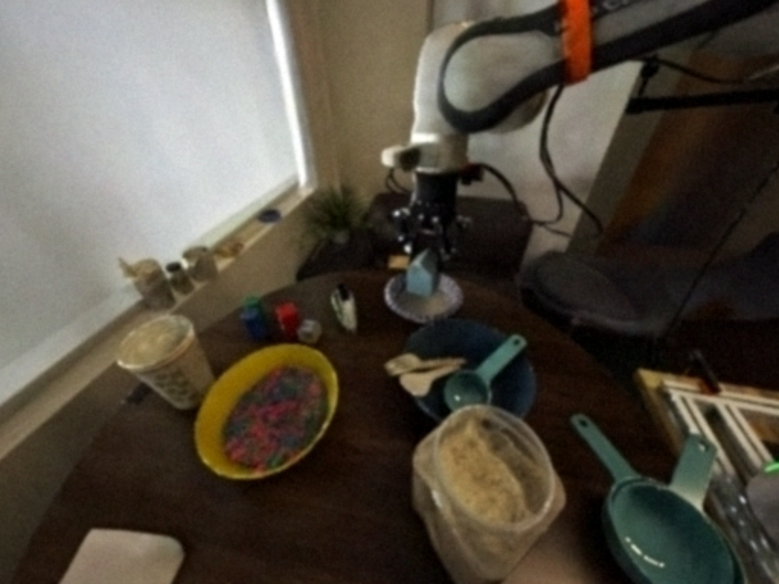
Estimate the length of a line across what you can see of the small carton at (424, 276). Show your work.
Physical size: about 8.2 cm
Opposite edges: (424, 251), (424, 295)
Size in the image = 295 - 251 = 44 px
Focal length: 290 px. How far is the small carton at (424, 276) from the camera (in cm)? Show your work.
Depth = focal length * physical size / size in the image = 290 * 8.2 / 44 = 54.0 cm
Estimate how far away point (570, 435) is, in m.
0.377
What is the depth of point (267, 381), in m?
0.432
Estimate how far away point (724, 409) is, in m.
0.593
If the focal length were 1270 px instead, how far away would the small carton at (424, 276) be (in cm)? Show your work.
Depth = focal length * physical size / size in the image = 1270 * 8.2 / 44 = 236.7 cm
